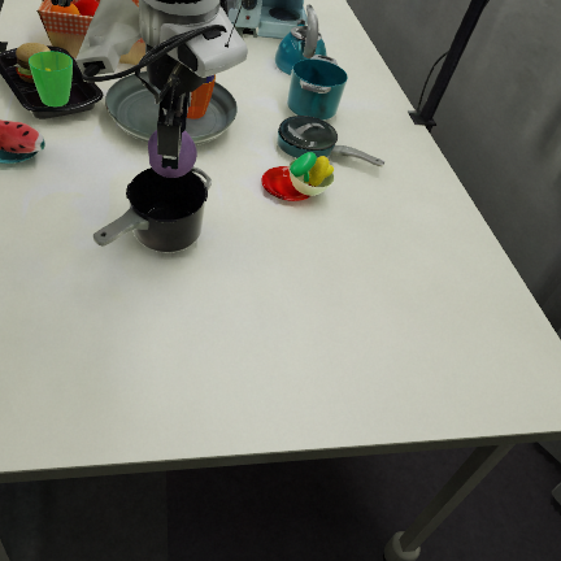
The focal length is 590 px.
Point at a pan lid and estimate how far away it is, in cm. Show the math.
Position in the image: (320, 135)
Endpoints: (280, 132), (337, 132)
Size in pixels = 337 − 280 = 57 px
Physical size ≈ 11.3 cm
Depth = focal length × physical size / size in pixels = 590 × 11.3 / 57 = 117.0 cm
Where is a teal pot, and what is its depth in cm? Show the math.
Position in the image: (316, 87)
Endpoints: (289, 81), (344, 92)
Size in pixels = √((344 − 289)² + (92 − 81)²) = 56 px
Physical size ≈ 11.2 cm
Depth = focal length × physical size / size in pixels = 590 × 11.2 / 56 = 118.0 cm
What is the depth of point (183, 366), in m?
0.756
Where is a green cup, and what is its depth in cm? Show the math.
Position in the image: (51, 87)
Endpoints: (33, 78), (71, 78)
Size in pixels = 71 − 33 = 38 px
Physical size ≈ 6.7 cm
Depth = focal length × physical size / size in pixels = 590 × 6.7 / 38 = 104.0 cm
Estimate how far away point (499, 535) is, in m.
1.466
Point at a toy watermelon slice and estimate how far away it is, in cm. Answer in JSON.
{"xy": [16, 140], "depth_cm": 97.5}
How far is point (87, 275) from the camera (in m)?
0.843
